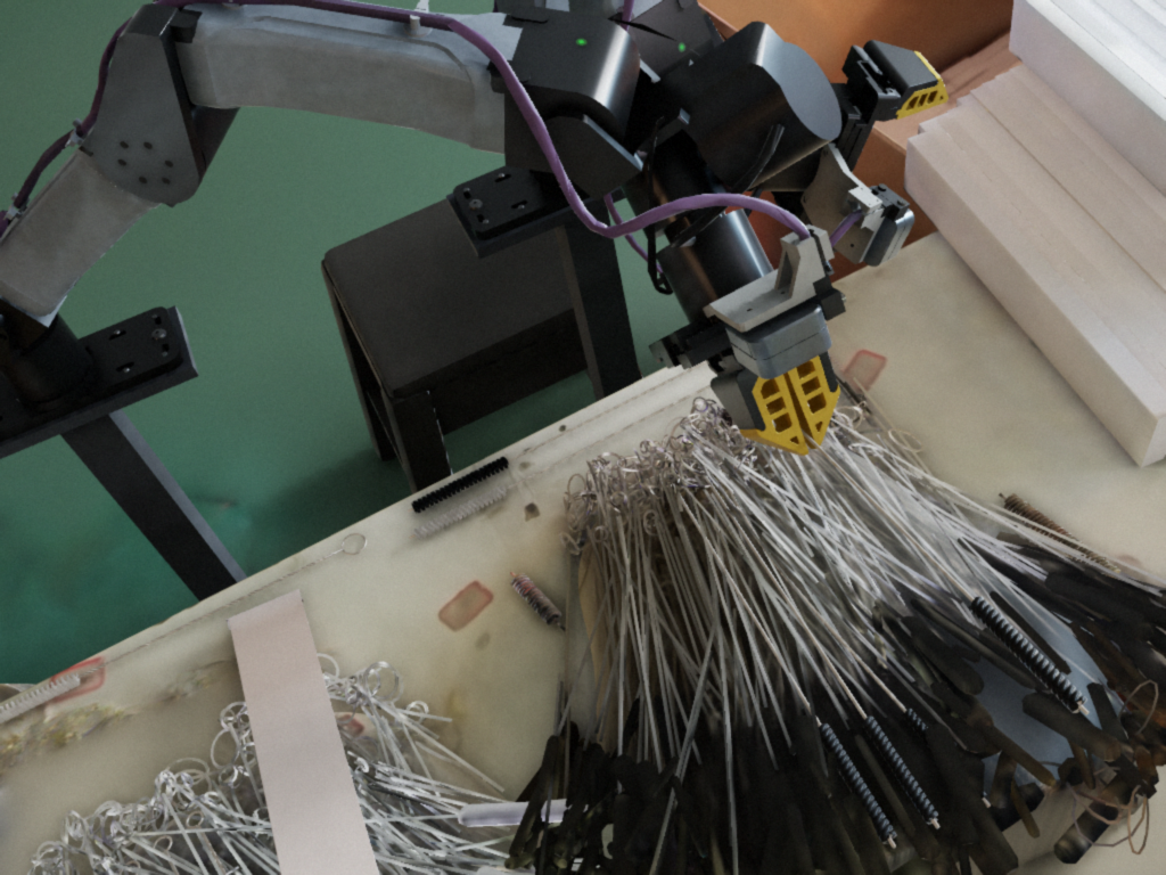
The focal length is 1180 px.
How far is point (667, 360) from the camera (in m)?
0.68
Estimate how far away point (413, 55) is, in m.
0.62
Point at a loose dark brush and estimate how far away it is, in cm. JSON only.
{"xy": [540, 605], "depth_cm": 77.2}
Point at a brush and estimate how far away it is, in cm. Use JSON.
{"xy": [994, 620], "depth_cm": 54.8}
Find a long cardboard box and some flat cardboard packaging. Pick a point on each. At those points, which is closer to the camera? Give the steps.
Long cardboard box: pixel (310, 751), depth ~ 69.9 cm
Flat cardboard packaging: pixel (1136, 103), depth ~ 83.8 cm
Depths: 69.9 < 83.8
Closer: long cardboard box
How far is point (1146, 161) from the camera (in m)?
0.85
